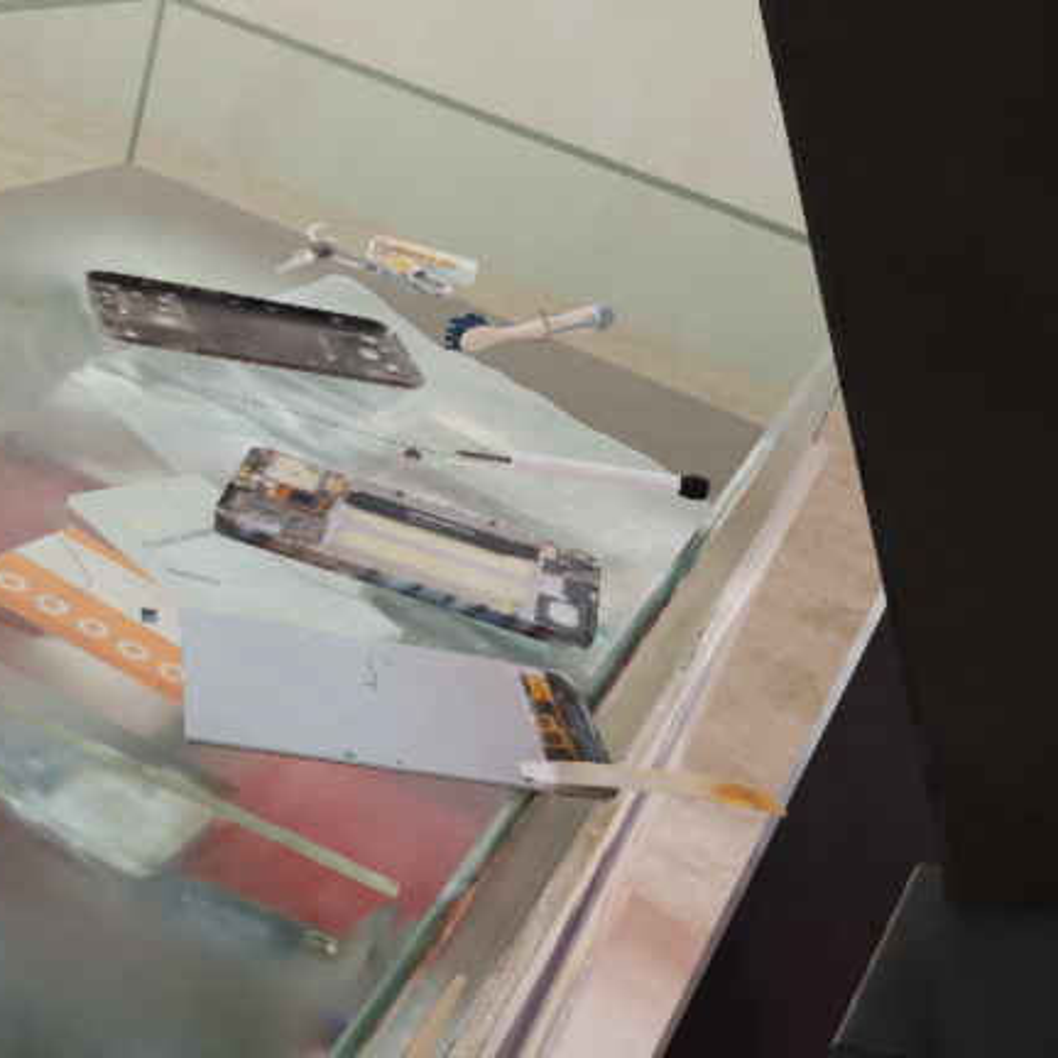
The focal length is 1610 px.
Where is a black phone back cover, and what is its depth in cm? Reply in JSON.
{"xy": [128, 312], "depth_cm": 70.5}
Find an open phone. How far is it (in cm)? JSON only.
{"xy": [324, 517], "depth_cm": 57.4}
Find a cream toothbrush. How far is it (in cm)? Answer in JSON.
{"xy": [596, 314], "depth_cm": 85.1}
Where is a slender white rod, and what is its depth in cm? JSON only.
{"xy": [674, 486], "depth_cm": 68.5}
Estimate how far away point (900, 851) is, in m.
0.799
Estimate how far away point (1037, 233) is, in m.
0.185
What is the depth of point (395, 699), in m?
0.489
